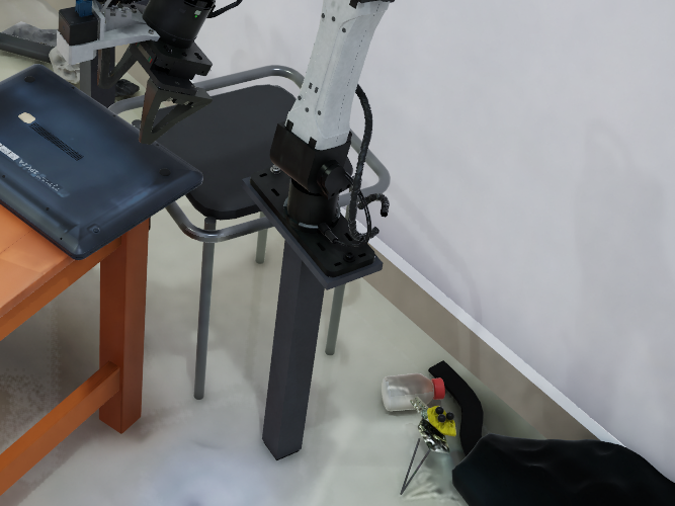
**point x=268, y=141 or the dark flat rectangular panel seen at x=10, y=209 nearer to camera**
dark flat rectangular panel seen at x=10, y=209

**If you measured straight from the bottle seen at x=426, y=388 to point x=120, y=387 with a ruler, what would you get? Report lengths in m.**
0.46

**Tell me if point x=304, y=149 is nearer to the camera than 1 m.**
Nope

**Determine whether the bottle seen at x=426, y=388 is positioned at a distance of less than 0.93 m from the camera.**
Nope

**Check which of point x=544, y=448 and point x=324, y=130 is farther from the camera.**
point x=544, y=448

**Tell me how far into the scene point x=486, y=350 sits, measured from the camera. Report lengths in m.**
2.20

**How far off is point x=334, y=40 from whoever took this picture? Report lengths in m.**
1.59

